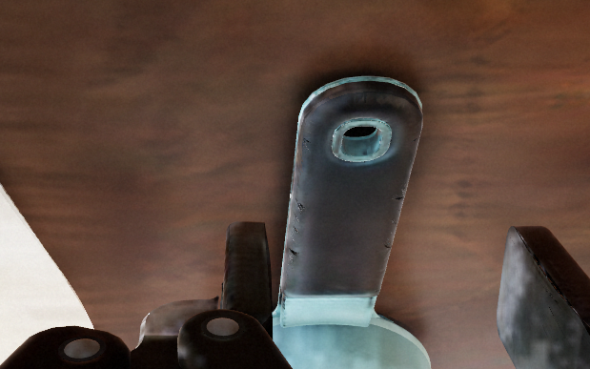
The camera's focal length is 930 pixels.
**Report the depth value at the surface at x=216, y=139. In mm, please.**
181

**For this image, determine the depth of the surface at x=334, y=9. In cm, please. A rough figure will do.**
16

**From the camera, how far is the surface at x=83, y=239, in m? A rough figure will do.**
0.21

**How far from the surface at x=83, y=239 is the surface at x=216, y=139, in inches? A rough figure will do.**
2

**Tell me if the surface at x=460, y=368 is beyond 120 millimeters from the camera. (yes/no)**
Yes

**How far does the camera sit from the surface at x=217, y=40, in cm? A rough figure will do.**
16

